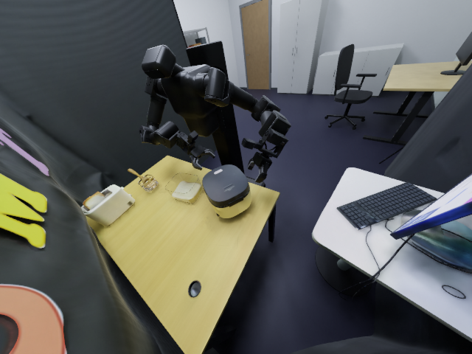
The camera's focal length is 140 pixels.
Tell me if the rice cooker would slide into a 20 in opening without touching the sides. yes
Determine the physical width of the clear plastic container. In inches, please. about 9.6 in
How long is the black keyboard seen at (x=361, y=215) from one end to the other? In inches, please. about 17.0 in
